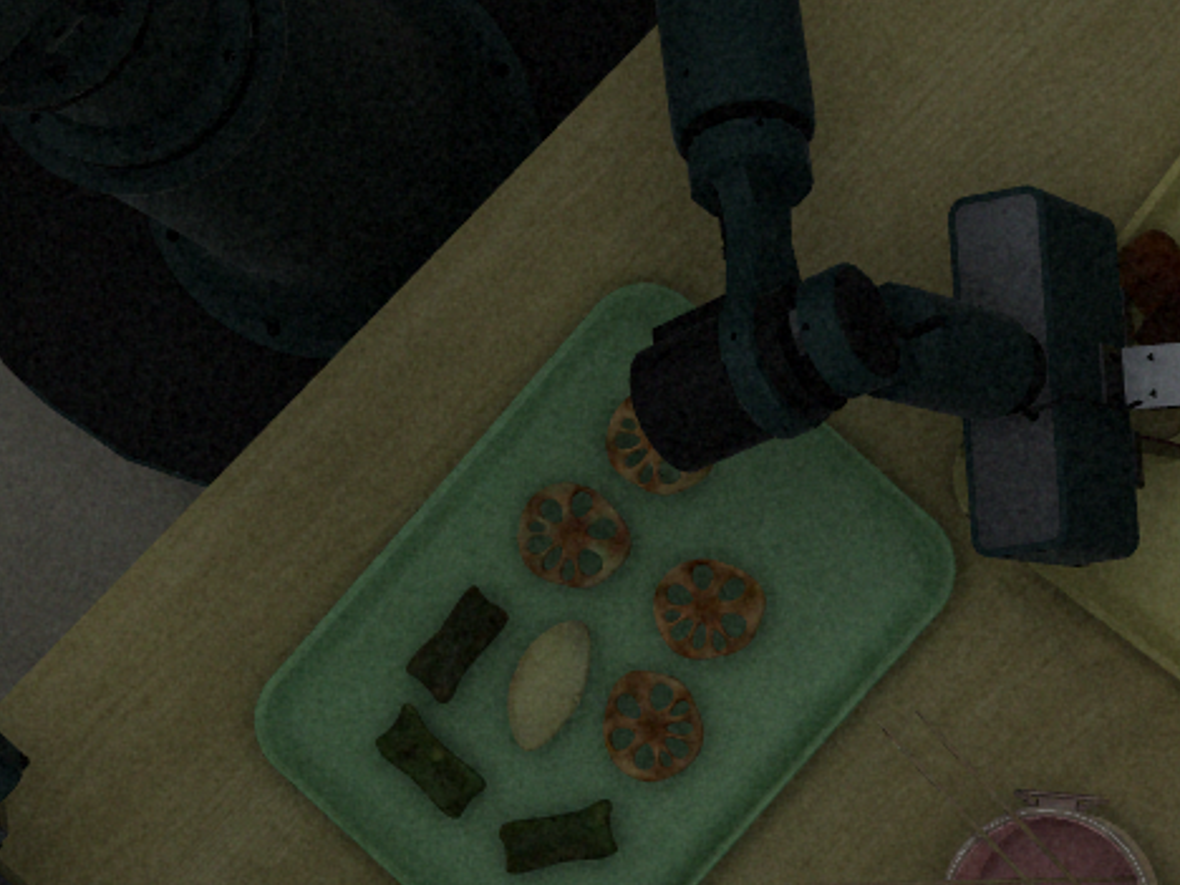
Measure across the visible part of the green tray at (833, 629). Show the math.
Actual size ≈ 22.4 cm
Opposite edges: (432, 494), (775, 799)
Apparent size = √((775 − 432)² + (799 − 494)²) = 459 px
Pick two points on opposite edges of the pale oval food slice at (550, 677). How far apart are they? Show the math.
Actual size ≈ 6.6 cm
Opposite edges: (518, 743), (579, 620)
Apparent size = √((579 − 518)² + (743 − 620)²) = 137 px
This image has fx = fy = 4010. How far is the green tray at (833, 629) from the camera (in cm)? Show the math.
Distance = focal length × actual size ÷ apparent size = 4010 × 22.4 ÷ 459 = 195.7 cm
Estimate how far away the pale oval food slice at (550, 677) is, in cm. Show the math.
Distance = focal length × actual size ÷ apparent size = 4010 × 6.6 ÷ 137 = 193.2 cm
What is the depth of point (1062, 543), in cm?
167.3
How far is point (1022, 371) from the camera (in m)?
1.65
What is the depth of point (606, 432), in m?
1.94
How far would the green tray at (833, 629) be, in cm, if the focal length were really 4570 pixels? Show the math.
Distance = focal length × actual size ÷ apparent size = 4570 × 22.4 ÷ 459 = 223.0 cm
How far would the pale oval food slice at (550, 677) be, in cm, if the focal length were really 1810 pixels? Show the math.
Distance = focal length × actual size ÷ apparent size = 1810 × 6.6 ÷ 137 = 87.2 cm
